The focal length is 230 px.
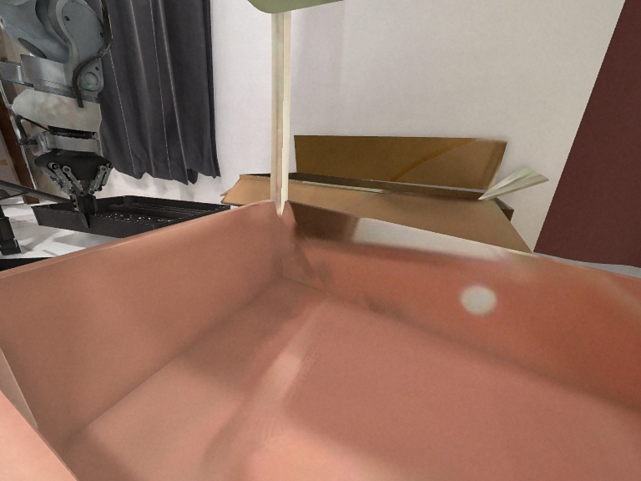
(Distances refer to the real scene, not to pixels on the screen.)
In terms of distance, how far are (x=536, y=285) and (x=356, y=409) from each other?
145 millimetres

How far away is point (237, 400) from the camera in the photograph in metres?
0.13

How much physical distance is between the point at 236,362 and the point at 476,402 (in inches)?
6.01

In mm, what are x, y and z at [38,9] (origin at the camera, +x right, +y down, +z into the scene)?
(-348, -285, 288)

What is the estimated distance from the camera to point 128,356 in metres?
0.13

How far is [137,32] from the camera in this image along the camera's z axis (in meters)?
0.55

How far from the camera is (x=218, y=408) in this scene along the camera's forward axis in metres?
0.13

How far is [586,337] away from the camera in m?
0.15

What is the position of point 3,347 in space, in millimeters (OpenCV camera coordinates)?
(-124, 42, 91)

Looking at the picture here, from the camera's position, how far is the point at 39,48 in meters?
0.31

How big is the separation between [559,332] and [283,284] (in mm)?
217

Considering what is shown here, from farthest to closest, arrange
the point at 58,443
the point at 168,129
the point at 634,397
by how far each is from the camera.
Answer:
the point at 168,129 → the point at 634,397 → the point at 58,443

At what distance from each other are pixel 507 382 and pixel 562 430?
3.0 cm

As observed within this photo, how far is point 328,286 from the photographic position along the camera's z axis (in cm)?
23.2

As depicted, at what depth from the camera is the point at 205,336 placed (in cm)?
17.1

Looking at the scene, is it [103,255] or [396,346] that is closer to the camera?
[103,255]

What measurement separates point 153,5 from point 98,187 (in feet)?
1.37

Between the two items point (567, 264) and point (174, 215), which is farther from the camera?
point (174, 215)

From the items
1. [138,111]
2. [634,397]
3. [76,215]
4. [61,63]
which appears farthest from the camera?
[138,111]

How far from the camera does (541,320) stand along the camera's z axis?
0.528 feet

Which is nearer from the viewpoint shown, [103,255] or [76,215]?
[103,255]

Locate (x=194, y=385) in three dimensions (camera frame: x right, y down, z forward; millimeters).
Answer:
(-75, 86, 138)

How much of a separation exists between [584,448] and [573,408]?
2.7 centimetres
